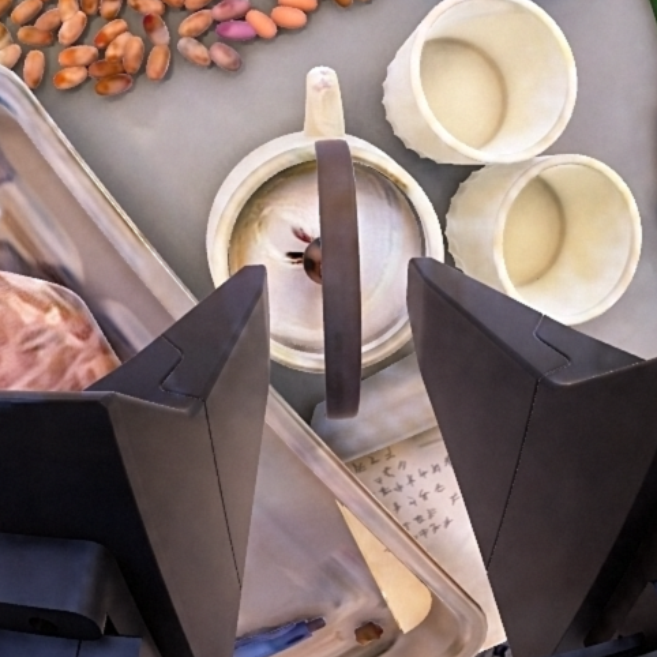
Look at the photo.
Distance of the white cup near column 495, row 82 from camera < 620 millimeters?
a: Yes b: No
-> a: Yes
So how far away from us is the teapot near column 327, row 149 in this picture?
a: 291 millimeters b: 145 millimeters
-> b: 145 millimeters
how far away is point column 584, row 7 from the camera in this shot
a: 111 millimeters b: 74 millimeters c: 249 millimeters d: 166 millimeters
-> c: 249 millimeters
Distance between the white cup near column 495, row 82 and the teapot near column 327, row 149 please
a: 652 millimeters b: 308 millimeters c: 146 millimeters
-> c: 146 millimeters
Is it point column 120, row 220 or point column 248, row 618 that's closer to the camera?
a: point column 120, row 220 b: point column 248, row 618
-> a: point column 120, row 220
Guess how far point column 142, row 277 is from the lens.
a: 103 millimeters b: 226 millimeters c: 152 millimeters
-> b: 226 millimeters
